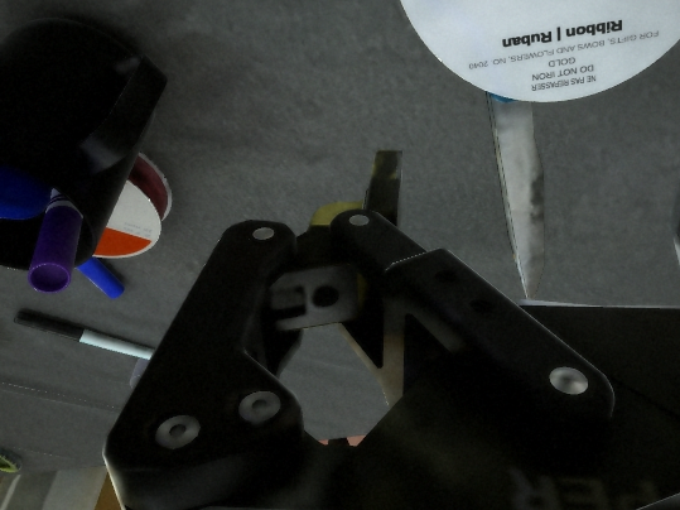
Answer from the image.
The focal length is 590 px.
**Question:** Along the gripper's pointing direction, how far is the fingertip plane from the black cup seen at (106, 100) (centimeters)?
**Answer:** 10.8 centimeters.

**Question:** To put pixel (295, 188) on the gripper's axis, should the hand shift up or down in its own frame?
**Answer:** Down.

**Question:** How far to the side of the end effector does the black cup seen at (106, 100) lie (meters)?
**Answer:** Left by 0.182 meters.

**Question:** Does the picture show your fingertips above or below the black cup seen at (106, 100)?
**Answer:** Below.

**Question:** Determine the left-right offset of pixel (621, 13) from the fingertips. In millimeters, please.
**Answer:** Right by 27 millimeters.

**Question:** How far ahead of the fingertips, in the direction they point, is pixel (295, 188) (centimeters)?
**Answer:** 18.9 centimeters.

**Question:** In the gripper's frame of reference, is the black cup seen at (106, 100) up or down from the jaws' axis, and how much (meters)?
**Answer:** Down by 0.016 meters.

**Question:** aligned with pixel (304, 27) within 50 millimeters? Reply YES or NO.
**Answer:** NO.

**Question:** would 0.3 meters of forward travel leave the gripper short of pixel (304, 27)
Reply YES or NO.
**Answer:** NO.

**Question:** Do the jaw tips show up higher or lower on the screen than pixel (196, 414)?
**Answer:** Higher.

